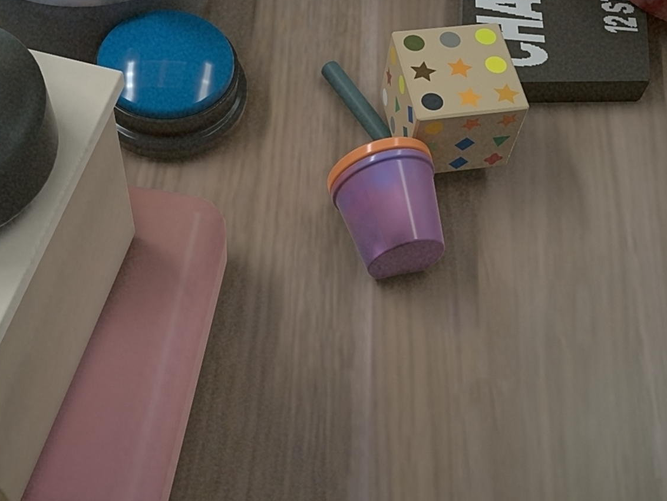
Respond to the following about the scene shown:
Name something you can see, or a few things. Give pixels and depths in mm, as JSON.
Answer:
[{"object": "beige patterned cube", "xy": [455, 94], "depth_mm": 511}, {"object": "purple cup", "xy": [377, 208], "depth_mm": 495}, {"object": "blue buzzer", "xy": [164, 85], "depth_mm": 531}, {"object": "dark teal rod", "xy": [343, 89], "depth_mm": 580}]

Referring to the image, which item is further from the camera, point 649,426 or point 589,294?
point 589,294

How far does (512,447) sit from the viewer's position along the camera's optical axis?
1.590 feet

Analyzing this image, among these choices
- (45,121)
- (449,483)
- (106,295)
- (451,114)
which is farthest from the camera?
(451,114)

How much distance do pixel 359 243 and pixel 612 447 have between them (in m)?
0.165

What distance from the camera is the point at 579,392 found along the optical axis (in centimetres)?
50.3

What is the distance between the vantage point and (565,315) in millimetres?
526

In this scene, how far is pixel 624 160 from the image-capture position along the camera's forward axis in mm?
585

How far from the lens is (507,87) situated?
51.6 cm

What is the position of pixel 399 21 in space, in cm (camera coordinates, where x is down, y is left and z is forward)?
(-14.8, -4.3, 62.8)

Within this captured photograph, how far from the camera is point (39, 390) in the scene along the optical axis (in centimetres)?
38.0

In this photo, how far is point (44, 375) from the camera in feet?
1.251

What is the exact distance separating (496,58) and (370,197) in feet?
0.355

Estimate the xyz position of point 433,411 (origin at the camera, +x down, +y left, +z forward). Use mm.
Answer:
(82, -51, 491)

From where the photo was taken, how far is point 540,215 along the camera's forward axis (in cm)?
55.9

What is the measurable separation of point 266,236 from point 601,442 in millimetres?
207

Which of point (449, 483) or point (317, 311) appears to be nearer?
point (449, 483)

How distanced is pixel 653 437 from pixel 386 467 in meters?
0.139
